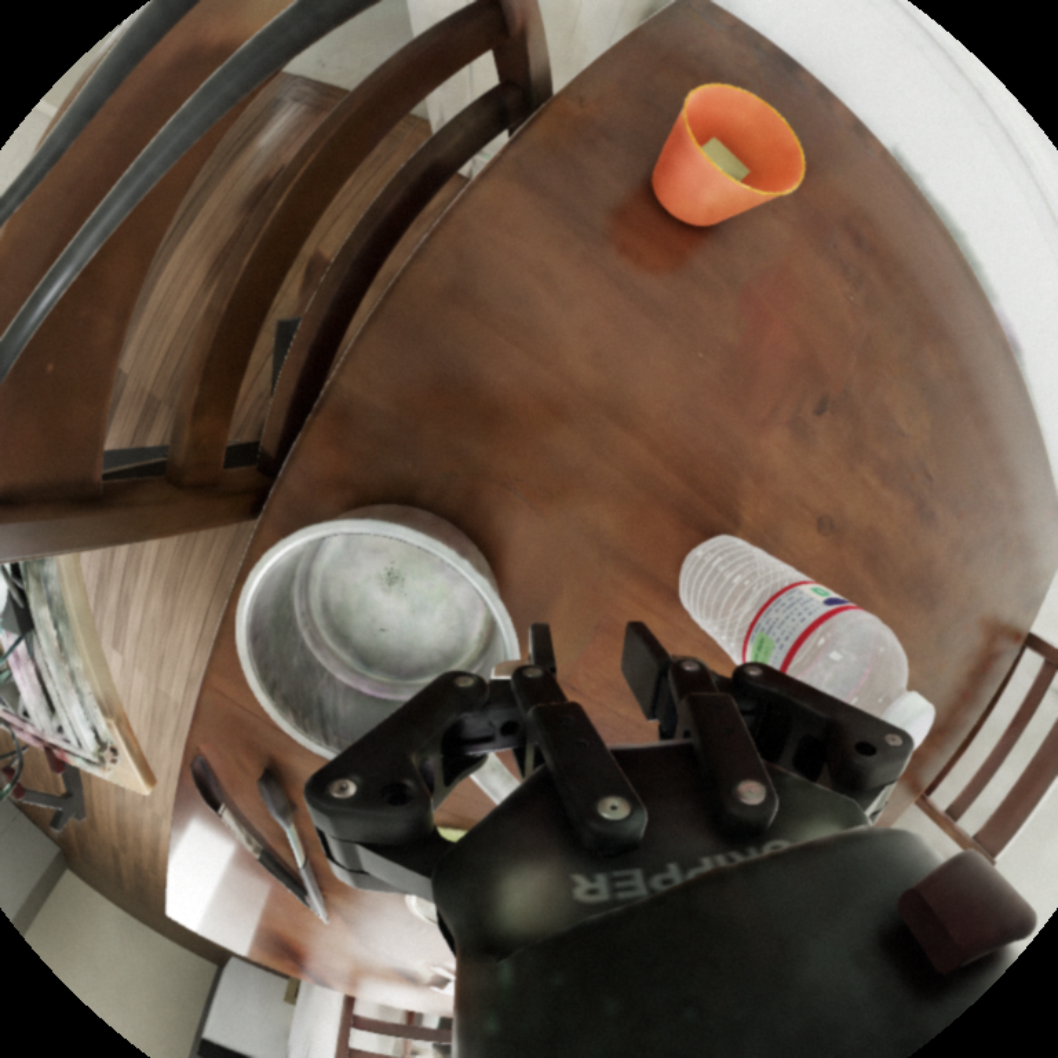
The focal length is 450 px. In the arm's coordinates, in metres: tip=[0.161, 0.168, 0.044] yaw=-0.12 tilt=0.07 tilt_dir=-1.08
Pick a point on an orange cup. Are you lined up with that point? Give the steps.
Orange cup: pixel (675, 188)
Going straight down, the gripper lands at: (546, 548)
Offset right in the image ≈ 0.063 m
Offset up in the image ≈ 0.230 m
Image right, in the arm's axes = (cos(yaw), sin(yaw)) = (cos(-0.12), sin(-0.12)) = (0.993, -0.120)
Image up, in the arm's axes = (-sin(yaw), cos(yaw)) = (0.120, 0.993)
Move = offset right * image right + offset up * image up = 0.063 * (0.993, -0.120) + 0.230 * (0.120, 0.993) = (0.090, 0.221) m
Target = tip + move = (0.161, 0.168) + (0.090, 0.221) = (0.251, 0.389) m
Distance to move = sqrt(0.090^2 + 0.221^2) = 0.239 m
Lined up (within 0.02 m)? 0.239 >= 0.02, so no
